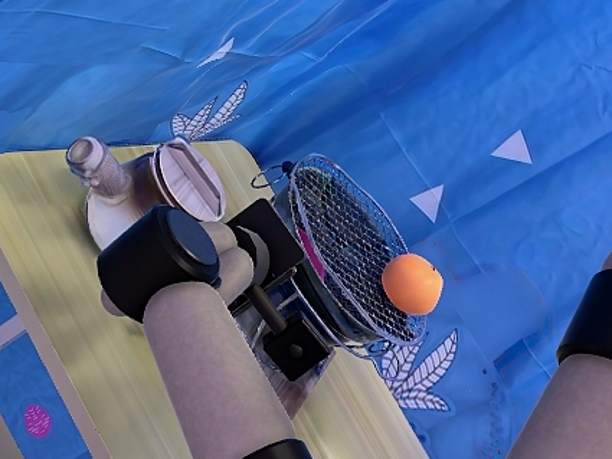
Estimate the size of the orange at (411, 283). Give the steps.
Real span ≈ 7.4 cm
Edges: (389, 261), (434, 307)
Span in pixels = √((434 − 389)² + (307 − 261)²) = 64 px
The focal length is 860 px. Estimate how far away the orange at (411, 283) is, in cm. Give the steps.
Depth = focal length × real span ÷ span in pixels = 860 × 7.4 ÷ 64 = 99.4 cm
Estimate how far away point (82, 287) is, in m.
0.848
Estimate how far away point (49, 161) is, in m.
0.916
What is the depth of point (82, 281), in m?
0.853
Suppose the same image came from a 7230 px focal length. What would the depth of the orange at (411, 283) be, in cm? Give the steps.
Depth = focal length × real span ÷ span in pixels = 7230 × 7.4 ÷ 64 = 836.0 cm
